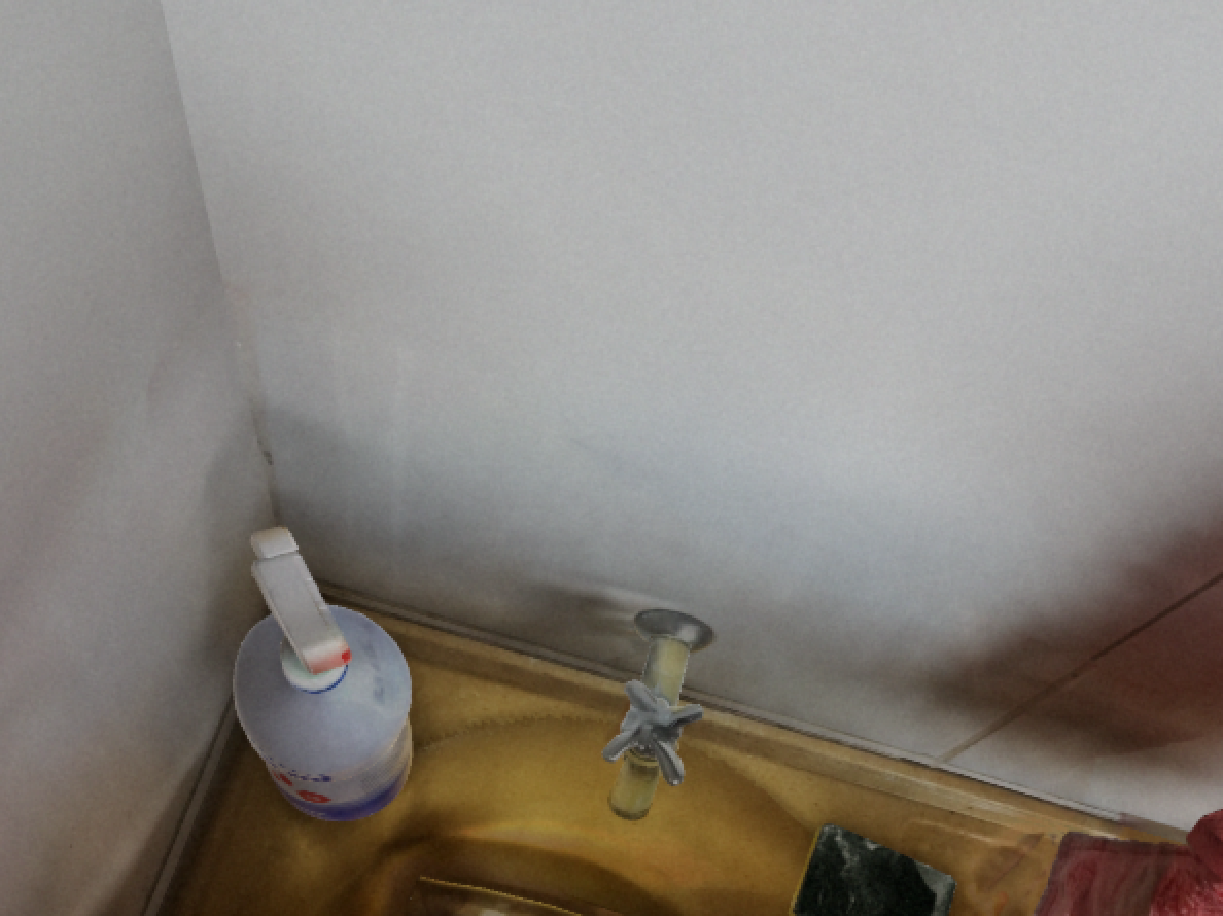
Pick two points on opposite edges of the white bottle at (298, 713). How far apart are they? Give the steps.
Real span ≈ 8.1 cm
Endpoints: (237, 713), (407, 713)
Apparent span = 407 - 237 = 170 px
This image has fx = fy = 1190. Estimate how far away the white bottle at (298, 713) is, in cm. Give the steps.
Distance from the camera = focal length × real span / apparent span = 1190 × 8.1 / 170 = 56.7 cm
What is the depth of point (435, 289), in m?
0.464
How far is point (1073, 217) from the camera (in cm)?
36.7
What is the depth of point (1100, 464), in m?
0.478
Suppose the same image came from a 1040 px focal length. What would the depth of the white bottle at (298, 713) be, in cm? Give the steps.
Distance from the camera = focal length × real span / apparent span = 1040 × 8.1 / 170 = 49.6 cm
